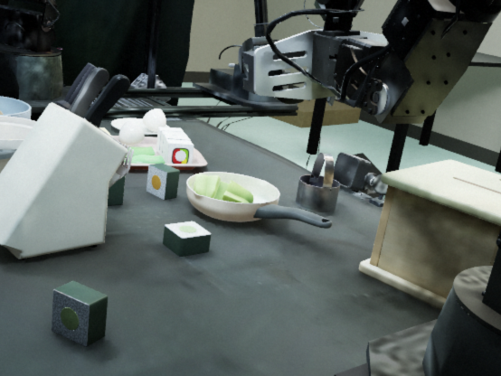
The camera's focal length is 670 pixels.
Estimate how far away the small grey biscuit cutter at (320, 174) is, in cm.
86.0
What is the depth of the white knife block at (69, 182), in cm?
62.2
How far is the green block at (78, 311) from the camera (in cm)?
51.1
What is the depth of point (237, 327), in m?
0.567
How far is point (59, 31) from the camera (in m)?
1.309
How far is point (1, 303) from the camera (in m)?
0.550
